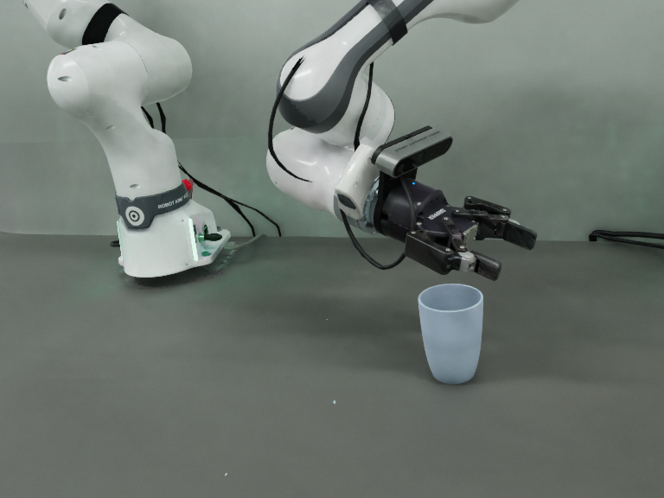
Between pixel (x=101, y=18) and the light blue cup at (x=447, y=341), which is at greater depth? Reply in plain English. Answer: Farther: pixel (x=101, y=18)
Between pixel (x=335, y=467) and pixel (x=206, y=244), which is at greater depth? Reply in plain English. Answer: Farther: pixel (x=206, y=244)
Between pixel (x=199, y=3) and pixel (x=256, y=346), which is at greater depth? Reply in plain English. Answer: Farther: pixel (x=199, y=3)
